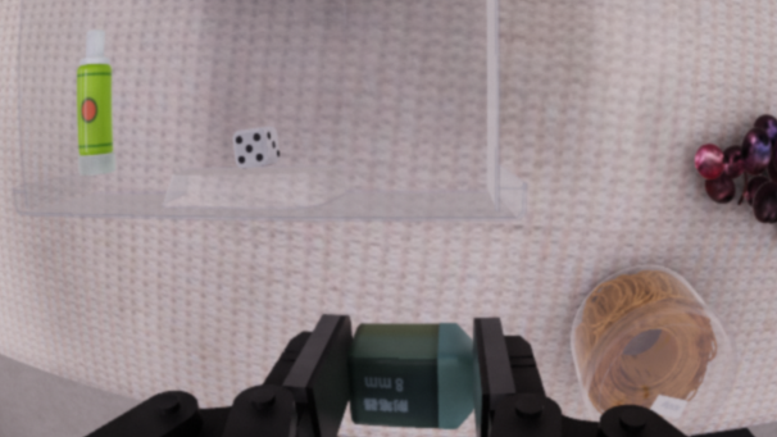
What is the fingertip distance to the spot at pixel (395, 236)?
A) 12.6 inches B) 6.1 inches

B

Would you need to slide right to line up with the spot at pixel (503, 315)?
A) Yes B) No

A

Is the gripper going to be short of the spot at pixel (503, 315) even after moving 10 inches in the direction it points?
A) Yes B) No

B

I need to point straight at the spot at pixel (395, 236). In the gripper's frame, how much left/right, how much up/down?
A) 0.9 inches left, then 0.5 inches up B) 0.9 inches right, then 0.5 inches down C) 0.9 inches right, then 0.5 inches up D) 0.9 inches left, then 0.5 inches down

D

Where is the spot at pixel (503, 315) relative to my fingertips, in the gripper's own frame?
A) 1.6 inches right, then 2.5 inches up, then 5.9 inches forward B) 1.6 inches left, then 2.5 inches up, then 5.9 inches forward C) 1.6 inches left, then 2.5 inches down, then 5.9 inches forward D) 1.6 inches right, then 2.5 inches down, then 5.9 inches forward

D

